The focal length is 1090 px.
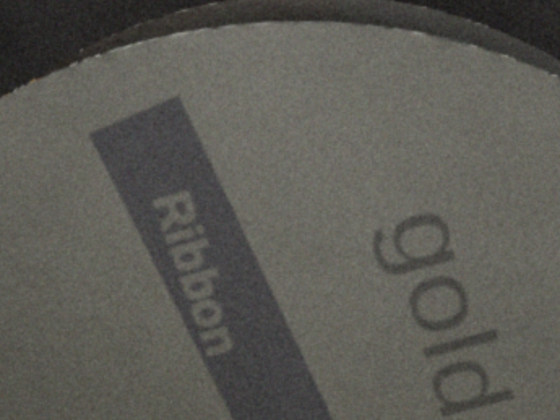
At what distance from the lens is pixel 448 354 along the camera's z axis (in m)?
0.075

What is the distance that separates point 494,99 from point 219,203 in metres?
0.019

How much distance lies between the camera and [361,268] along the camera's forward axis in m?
0.073

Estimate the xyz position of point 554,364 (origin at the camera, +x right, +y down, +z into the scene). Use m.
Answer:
(0.019, 0.011, 0.075)

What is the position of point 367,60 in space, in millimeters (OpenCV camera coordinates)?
(6, -10, 69)

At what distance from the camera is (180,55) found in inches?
2.72

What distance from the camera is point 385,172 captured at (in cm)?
7.1

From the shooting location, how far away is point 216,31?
2.70 inches

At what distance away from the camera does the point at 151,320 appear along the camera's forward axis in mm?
75

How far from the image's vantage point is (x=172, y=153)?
7.1 cm

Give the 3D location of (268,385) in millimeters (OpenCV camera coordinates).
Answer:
(-1, 12, 76)

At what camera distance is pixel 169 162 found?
0.234 feet

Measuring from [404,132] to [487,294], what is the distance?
0.042 feet

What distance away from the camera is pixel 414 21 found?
86 millimetres
